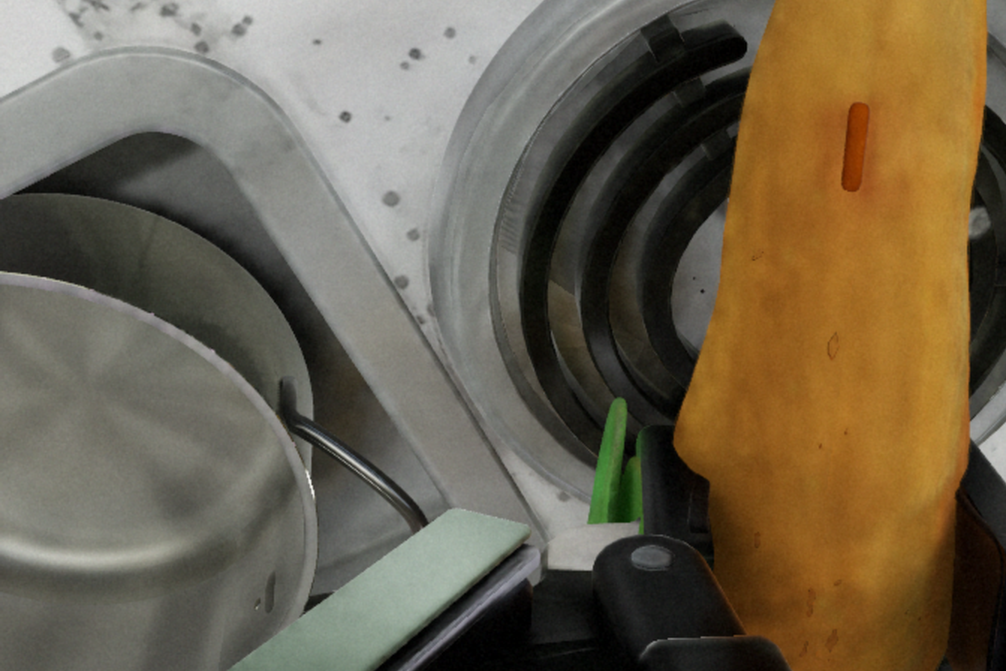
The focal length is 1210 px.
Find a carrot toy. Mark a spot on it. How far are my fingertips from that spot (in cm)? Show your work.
Where the fingertips would meet: at (802, 485), depth ≈ 17.1 cm
Carrot toy: at (876, 113), depth ≈ 13.1 cm
Forward = object depth - fingertip depth = 13.1 - 17.1 = -4.0 cm
Right of the fingertips ≈ 0.1 cm
Down from the fingertips ≈ -4.6 cm
Straight-line distance = sqrt(forward^2 + right^2 + down^2) = sqrt((-4.0)^2 + 0.1^2 + (-4.6)^2) = 6.1 cm
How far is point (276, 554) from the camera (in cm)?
31.1
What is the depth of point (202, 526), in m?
0.338
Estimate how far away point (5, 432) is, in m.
0.318
